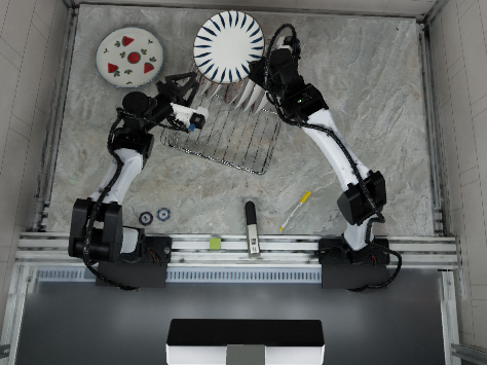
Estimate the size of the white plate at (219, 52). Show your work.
Real size ≈ 20.3 cm
Edges: (205, 77), (250, 15)
Size in the image = √((250 − 205)² + (77 − 15)²) = 77 px
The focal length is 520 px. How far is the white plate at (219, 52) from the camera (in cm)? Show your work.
Distance = focal length × real size / size in the image = 520 × 20.3 / 77 = 137.1 cm
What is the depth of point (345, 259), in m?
1.45
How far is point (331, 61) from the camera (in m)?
1.67
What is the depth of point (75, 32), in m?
1.65
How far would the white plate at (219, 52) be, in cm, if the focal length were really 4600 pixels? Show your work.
Distance = focal length × real size / size in the image = 4600 × 20.3 / 77 = 1212.7 cm
